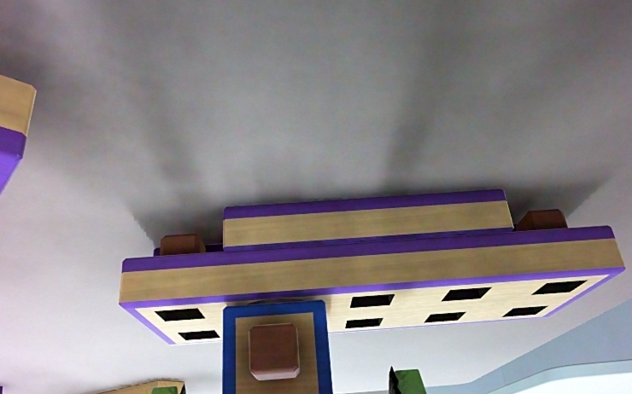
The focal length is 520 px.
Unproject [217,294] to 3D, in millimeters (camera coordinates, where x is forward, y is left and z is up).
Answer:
(160, 30, -30)

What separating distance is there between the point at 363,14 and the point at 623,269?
122mm

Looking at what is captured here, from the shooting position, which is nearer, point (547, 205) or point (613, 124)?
point (613, 124)

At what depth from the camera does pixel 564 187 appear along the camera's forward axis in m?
0.18

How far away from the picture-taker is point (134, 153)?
5.60 inches

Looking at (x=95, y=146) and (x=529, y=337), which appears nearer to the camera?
(x=95, y=146)

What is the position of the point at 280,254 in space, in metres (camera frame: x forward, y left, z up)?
(0.166, 0.011, -0.018)

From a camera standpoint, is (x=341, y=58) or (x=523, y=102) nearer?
(x=341, y=58)

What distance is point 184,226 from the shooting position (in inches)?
7.37

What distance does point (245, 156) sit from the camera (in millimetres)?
148

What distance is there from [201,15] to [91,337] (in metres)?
0.28

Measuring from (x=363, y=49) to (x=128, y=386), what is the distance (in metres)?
0.49

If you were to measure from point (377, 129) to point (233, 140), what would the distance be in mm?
39

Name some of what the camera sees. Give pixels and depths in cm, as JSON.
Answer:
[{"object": "rectangular wooden toy block", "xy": [363, 214], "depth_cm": 17.2}]

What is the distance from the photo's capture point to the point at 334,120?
0.14 metres

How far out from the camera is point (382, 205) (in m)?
0.17

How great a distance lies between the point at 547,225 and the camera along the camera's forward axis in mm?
180

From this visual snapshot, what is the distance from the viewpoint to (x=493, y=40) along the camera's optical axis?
113 mm
